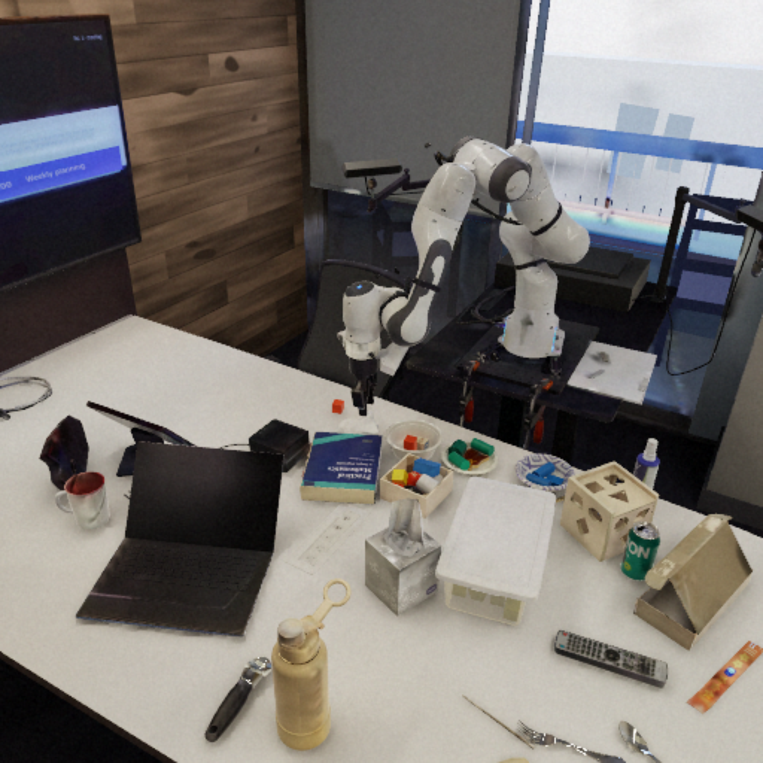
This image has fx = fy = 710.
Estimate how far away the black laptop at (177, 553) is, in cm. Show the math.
Physical size ≈ 40.6 cm
Edges: (169, 628), (190, 445)
Size in pixels = sqrt((190 - 169)^2 + (628 - 445)^2) = 184 px
Depth = focal length * physical size / size in pixels = 710 * 40.6 / 184 = 156.7 cm
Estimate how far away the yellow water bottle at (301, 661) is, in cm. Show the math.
Physical size ≈ 9.0 cm
Edges: (271, 657), (327, 666)
Size in pixels = sqrt((327 - 271)^2 + (666 - 657)^2) = 57 px
Depth = focal length * physical size / size in pixels = 710 * 9.0 / 57 = 112.1 cm
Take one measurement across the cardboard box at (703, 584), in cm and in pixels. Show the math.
Physical size ≈ 17.3 cm
Edges: (668, 552), (728, 607)
Size in pixels = sqrt((728 - 668)^2 + (607 - 552)^2) = 81 px
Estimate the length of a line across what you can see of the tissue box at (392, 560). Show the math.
Physical size ≈ 16.8 cm
Edges: (365, 574), (434, 539)
Size in pixels = sqrt((434 - 365)^2 + (574 - 539)^2) = 77 px
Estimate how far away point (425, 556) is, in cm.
140.3
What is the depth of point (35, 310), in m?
2.291
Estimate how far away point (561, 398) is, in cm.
189.6
